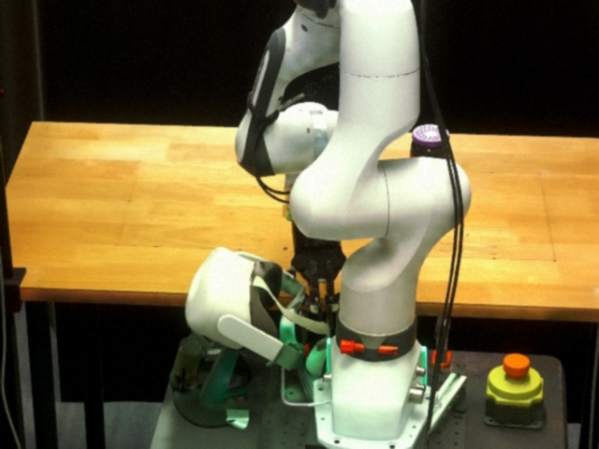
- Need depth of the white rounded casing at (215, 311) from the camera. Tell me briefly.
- Its depth is about 9.1 ft.
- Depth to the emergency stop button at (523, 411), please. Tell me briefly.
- Somewhere near 9.4 ft.
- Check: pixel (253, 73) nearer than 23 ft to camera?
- Yes.
